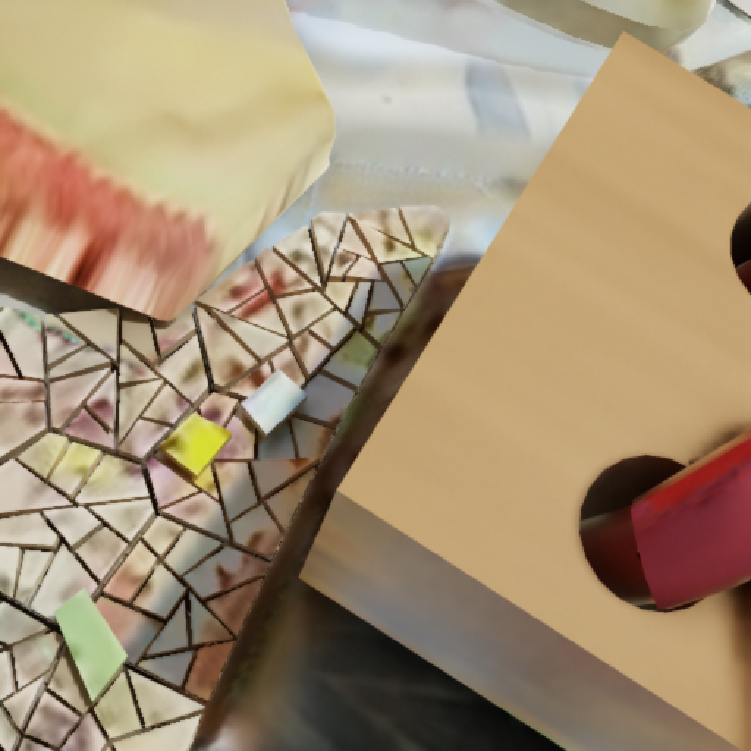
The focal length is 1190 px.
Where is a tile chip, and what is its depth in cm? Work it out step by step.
Pixel: (81, 625)
Edge pixels: (70, 598), (111, 681)
Span in pixels = sqrt((111 - 70)^2 + (681 - 598)^2) = 93 px
Real span ≈ 1.6 cm
Depth = focal length * real span / span in pixels = 1190 * 1.6 / 93 = 20.5 cm
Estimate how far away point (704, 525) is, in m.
0.139
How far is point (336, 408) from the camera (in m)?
0.230
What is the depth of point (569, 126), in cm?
16.6
